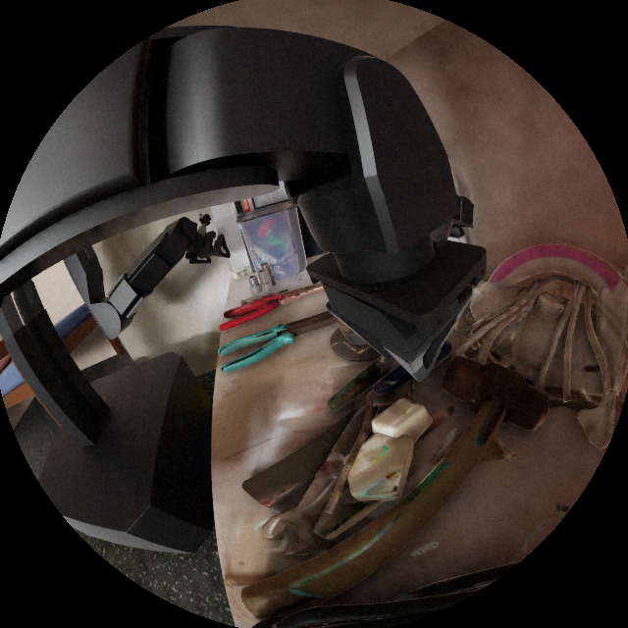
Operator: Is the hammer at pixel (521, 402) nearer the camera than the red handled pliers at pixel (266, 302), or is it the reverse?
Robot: The hammer.
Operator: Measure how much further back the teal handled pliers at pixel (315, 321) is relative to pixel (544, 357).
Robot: About 19.2 centimetres.
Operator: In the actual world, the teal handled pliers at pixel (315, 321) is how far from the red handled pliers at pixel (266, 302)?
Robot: About 14.0 centimetres.
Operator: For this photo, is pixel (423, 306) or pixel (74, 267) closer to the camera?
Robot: Pixel (423, 306).
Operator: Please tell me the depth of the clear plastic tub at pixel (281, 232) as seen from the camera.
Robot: About 50.0 centimetres.
